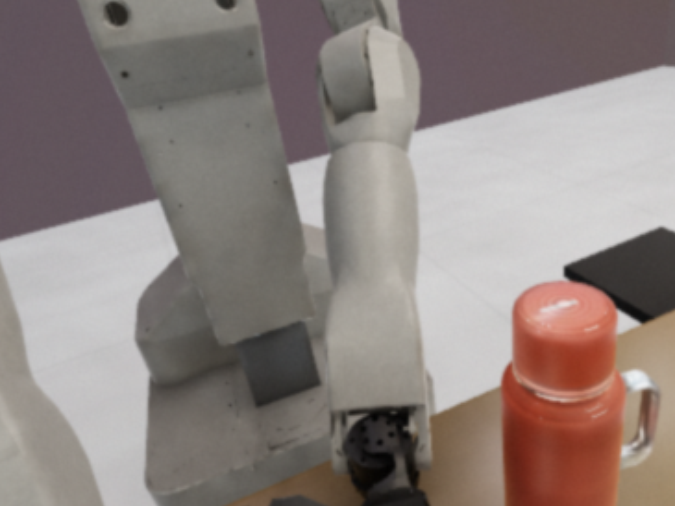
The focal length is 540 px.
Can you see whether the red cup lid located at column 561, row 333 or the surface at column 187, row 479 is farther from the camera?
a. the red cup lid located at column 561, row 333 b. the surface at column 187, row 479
b. the surface at column 187, row 479

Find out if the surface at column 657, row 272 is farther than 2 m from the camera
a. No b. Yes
a. No

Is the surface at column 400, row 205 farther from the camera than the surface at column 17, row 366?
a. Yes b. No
a. Yes

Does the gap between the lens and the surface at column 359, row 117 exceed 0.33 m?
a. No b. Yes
b. Yes

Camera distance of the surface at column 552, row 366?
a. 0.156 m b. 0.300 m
b. 0.300 m

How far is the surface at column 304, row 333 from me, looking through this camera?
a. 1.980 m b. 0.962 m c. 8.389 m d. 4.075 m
b. 0.962 m

